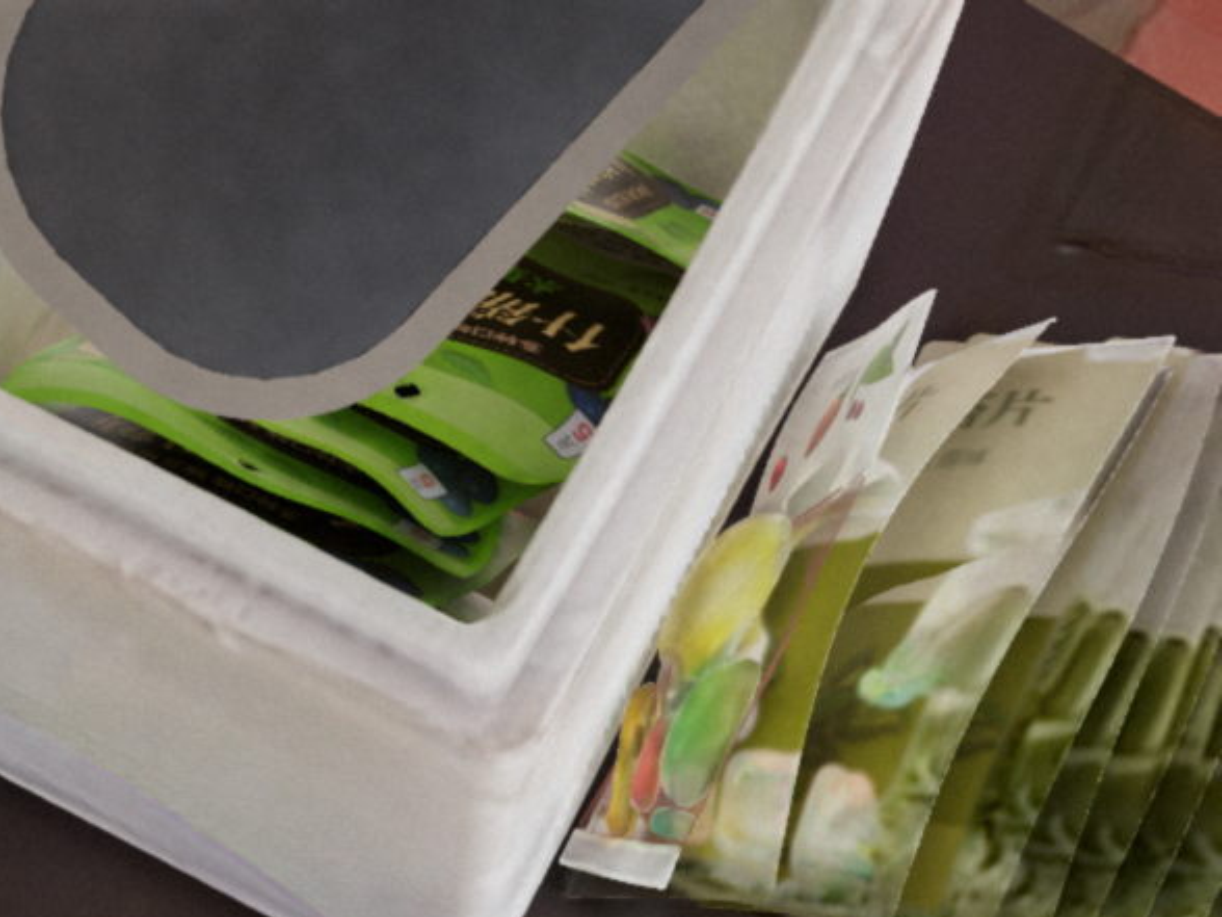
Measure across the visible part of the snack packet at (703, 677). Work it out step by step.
Real span ≈ 16.7 cm
Endpoints: (605, 877), (873, 331)
Span in the image = √((873 − 605)² + (877 − 331)²) = 608 px
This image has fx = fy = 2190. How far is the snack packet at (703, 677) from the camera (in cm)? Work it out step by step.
Distance from the camera = focal length × real span ÷ span in the image = 2190 × 16.7 ÷ 608 = 60.2 cm
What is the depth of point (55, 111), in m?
0.184
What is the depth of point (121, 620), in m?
0.458
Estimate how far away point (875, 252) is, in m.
0.689
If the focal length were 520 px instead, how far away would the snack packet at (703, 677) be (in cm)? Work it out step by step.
Distance from the camera = focal length × real span ÷ span in the image = 520 × 16.7 ÷ 608 = 14.3 cm
